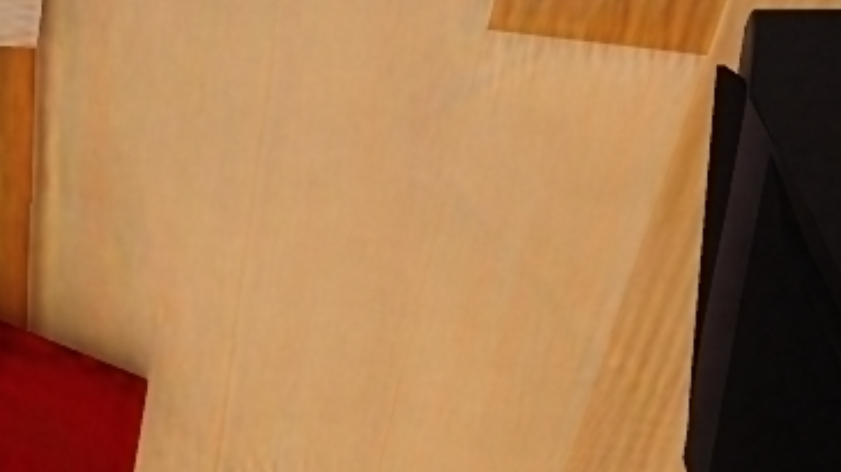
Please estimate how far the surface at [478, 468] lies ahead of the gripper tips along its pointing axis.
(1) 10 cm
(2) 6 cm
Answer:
1
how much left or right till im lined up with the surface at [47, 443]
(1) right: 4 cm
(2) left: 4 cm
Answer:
2
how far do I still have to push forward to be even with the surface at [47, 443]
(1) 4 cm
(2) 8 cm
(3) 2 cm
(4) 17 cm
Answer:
2
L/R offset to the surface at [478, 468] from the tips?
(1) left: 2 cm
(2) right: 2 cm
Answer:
2
